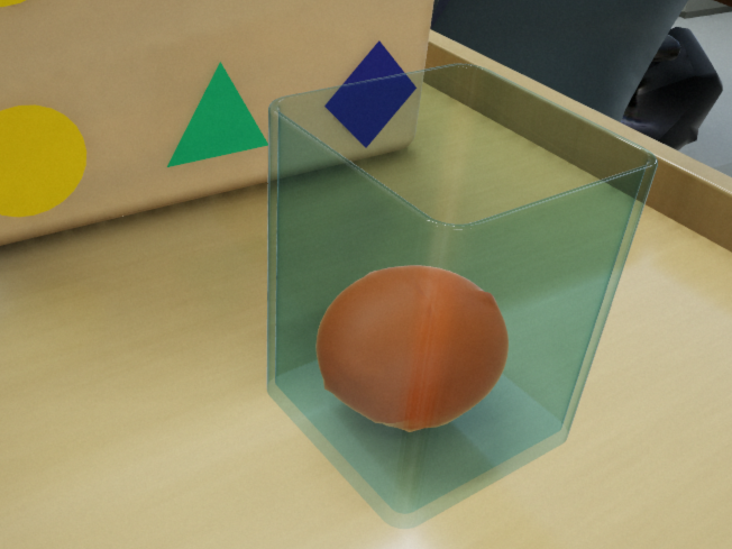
Range to the translucent green container at (457, 268), in cm?
Roughly 14.7 cm.
How far does the spot at pixel (692, 248) lie from the point of view of this shot, in cm?
Roughly 29.7 cm.
quick q: the spot at pixel (261, 502) farther from cam than the spot at pixel (640, 5)?
No.
Is the spot at pixel (81, 138) or is the spot at pixel (158, 414) the farther one from the camera?
The spot at pixel (81, 138).
